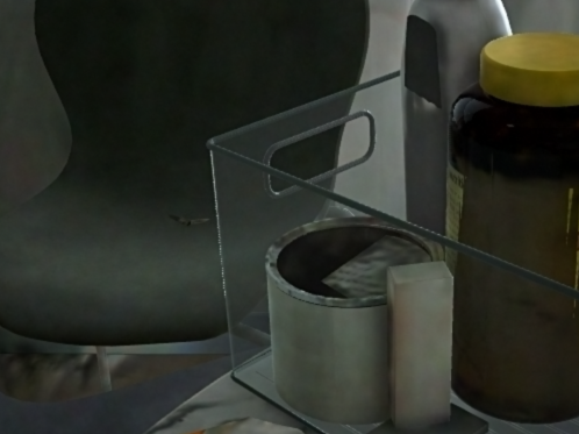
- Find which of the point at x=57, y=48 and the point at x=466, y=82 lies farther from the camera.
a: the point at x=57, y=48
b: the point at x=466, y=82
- a: the point at x=57, y=48
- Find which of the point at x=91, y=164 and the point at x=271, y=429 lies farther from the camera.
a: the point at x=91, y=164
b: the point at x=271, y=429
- a: the point at x=91, y=164
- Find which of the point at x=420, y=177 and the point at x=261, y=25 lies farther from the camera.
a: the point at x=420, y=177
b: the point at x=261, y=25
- b: the point at x=261, y=25
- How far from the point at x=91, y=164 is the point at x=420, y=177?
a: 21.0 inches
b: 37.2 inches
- b: 37.2 inches
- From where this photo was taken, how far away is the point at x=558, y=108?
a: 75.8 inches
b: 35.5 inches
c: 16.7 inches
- c: 16.7 inches
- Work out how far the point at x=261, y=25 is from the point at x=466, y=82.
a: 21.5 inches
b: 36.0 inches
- b: 36.0 inches
